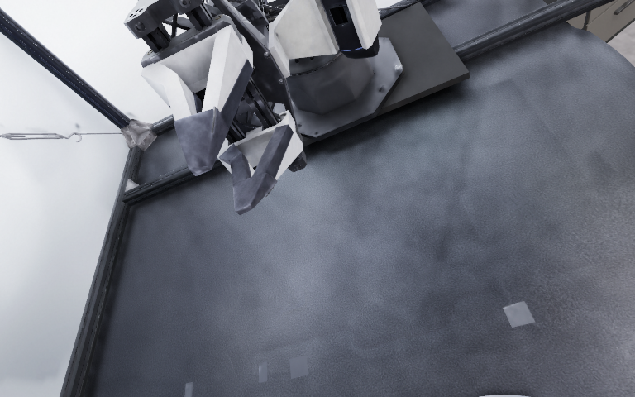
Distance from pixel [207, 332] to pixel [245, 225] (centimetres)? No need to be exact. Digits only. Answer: 15
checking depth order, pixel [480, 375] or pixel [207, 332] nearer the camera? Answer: pixel [480, 375]
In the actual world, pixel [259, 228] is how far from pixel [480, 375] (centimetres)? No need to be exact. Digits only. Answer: 31
